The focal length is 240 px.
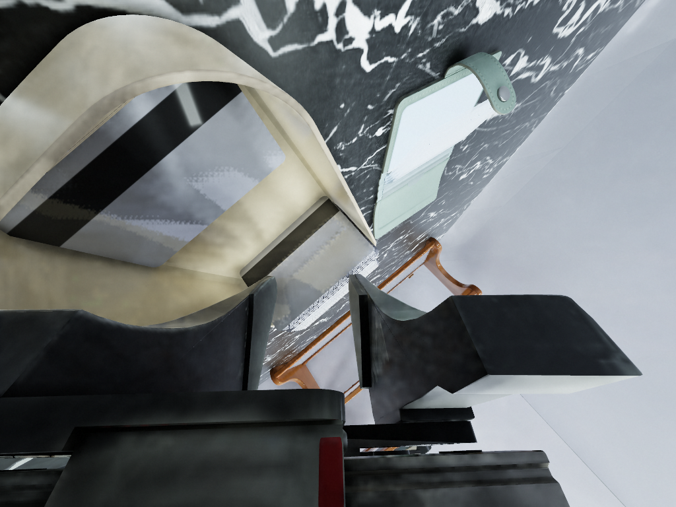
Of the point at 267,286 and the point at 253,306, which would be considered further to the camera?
the point at 267,286

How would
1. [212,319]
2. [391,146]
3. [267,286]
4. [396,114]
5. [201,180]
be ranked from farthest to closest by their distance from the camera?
[391,146]
[396,114]
[267,286]
[201,180]
[212,319]

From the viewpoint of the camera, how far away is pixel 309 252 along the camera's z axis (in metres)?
0.163

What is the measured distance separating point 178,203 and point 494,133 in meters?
0.358

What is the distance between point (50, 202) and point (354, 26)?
12.7 cm

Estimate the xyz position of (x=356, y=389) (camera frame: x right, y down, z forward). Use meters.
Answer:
(0.041, 0.305, 0.530)

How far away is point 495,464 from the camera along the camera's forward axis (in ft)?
0.096

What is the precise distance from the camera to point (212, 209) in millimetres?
113

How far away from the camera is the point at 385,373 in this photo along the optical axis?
0.083 meters

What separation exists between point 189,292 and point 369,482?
0.430 feet

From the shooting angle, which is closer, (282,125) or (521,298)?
(521,298)

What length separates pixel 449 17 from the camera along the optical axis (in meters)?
0.124

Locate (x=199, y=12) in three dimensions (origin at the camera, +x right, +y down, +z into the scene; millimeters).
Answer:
(-40, -70, 69)

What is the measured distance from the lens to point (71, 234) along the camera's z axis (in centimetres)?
8.4

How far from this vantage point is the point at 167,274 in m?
0.124

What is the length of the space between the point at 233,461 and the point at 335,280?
132 mm

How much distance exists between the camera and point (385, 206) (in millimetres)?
247

